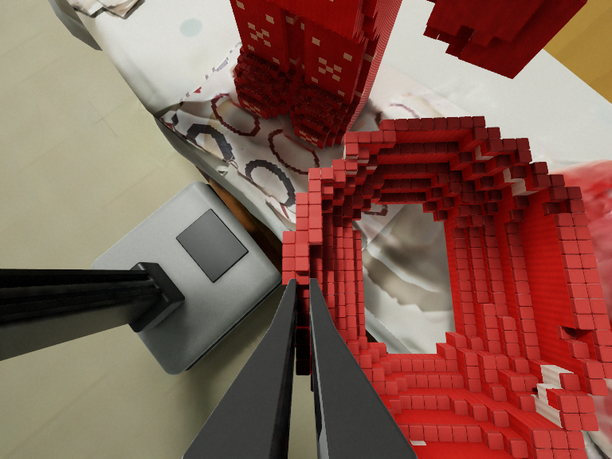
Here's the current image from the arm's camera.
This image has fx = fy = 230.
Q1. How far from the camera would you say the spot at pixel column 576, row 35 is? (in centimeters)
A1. 64.7

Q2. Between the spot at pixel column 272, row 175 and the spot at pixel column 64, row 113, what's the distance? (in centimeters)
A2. 143.0

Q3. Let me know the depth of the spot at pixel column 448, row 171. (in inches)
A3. 6.1

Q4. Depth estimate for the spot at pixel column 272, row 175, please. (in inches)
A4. 9.8

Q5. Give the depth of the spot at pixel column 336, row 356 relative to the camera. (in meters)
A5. 0.074

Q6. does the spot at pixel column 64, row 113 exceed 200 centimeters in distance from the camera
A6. No

